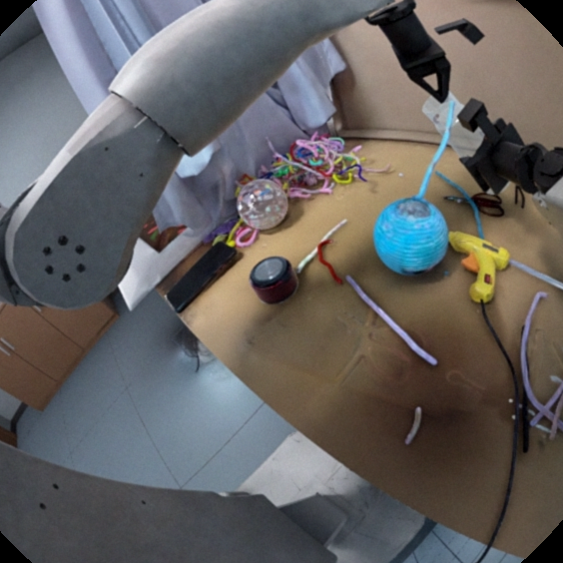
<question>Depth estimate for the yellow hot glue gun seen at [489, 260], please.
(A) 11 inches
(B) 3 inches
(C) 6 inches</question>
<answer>(A) 11 inches</answer>
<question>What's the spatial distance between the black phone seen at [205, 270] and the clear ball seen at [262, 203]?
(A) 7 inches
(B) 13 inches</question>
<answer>(A) 7 inches</answer>
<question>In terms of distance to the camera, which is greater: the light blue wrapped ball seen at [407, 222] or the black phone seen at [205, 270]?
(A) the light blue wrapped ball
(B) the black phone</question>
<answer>(B) the black phone</answer>
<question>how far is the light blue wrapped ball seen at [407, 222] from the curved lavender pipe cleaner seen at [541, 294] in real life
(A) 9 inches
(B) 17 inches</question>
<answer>(A) 9 inches</answer>
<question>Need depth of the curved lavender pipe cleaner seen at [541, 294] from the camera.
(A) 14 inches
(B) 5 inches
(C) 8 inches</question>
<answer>(C) 8 inches</answer>
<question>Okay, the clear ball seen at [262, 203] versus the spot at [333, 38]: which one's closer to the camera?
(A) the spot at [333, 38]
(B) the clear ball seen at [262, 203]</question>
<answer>(B) the clear ball seen at [262, 203]</answer>
